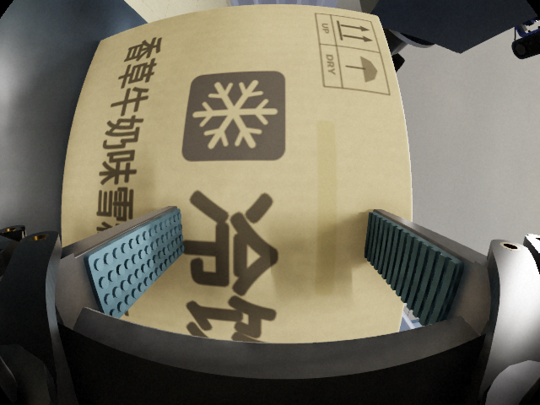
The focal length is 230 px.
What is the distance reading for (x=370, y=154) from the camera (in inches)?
3.96

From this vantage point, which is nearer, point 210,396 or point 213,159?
point 210,396

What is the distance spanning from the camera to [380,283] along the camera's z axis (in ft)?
0.320

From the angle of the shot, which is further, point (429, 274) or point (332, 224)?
point (332, 224)

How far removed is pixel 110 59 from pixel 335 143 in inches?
6.50

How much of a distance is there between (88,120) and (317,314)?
0.180 m

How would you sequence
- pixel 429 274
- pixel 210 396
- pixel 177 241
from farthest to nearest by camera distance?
pixel 177 241 → pixel 429 274 → pixel 210 396

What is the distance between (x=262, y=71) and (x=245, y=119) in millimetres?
30

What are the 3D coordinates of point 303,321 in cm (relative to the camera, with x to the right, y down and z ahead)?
(1.6, 5.8, 9.8)

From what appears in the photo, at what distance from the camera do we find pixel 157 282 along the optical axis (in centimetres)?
10.1

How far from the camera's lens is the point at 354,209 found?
10.0 cm

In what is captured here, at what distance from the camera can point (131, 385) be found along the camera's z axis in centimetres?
1.3

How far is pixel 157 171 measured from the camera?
104mm

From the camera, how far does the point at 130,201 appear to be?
10.4cm

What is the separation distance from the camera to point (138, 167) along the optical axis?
0.105m

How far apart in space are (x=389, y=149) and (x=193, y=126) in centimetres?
9.9

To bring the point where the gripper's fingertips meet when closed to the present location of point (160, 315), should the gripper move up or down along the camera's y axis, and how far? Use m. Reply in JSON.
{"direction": "down", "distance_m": 0.049}

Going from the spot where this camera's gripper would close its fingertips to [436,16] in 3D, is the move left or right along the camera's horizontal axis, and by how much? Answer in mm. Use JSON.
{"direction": "right", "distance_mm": 257}

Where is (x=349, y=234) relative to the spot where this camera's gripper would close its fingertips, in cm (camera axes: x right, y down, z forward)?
(3.4, 0.3, -1.4)

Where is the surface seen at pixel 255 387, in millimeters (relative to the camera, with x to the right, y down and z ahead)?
(-1, 16, 15)

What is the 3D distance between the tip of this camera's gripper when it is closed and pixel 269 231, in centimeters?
1.3

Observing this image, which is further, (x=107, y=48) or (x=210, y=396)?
(x=107, y=48)

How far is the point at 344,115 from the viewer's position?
0.335 feet

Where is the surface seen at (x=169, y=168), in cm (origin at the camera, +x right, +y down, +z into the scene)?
(-5.0, -1.7, 10.4)

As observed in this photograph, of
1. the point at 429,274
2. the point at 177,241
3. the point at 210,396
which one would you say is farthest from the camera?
the point at 177,241

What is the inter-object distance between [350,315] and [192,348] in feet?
0.327

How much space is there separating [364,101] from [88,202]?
16.7cm
